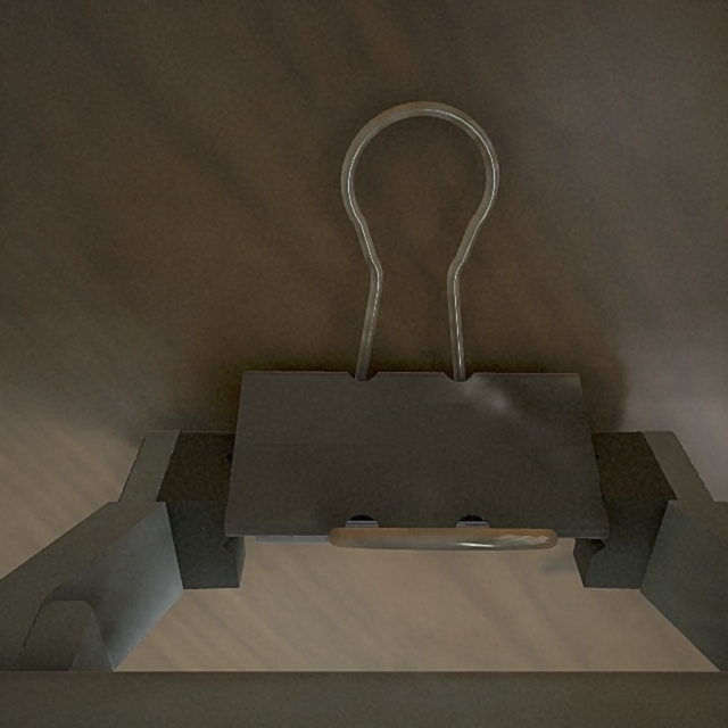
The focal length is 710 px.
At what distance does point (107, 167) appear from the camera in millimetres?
95

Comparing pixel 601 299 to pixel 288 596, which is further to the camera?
pixel 288 596

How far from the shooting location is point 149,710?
0.060 m

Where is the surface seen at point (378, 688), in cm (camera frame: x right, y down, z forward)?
(0.1, 2.9, 6.3)

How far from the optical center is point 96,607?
88 millimetres

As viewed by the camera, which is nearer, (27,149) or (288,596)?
(27,149)

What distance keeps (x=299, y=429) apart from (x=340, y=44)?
0.168ft

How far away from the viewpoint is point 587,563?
0.102 metres

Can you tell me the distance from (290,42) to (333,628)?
0.113m

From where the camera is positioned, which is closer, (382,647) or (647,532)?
(647,532)

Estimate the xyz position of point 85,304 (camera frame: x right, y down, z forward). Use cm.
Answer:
(-4.2, -0.9, 10.7)

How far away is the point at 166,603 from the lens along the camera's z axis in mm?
101

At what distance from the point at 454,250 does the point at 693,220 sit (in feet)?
0.109

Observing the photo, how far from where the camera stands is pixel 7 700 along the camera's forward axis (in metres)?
0.061

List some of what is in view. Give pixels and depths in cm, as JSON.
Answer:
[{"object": "binder clip", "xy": [398, 465], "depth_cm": 9.9}]

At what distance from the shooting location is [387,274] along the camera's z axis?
10.4 cm

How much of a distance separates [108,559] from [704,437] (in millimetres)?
95

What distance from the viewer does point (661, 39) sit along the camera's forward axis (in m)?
0.086
